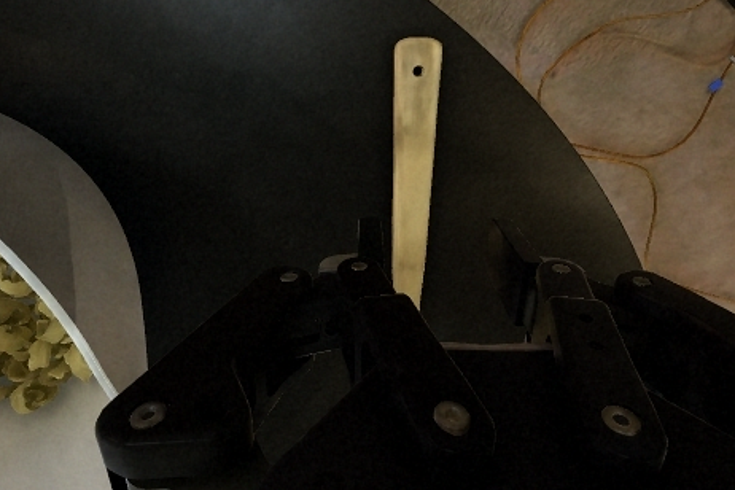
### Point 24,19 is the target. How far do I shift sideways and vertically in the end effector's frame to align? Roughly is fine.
Left by 21 cm, up by 8 cm.

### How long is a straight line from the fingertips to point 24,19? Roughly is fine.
25 cm.

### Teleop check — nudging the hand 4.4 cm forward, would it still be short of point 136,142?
Yes.

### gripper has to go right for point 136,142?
No.

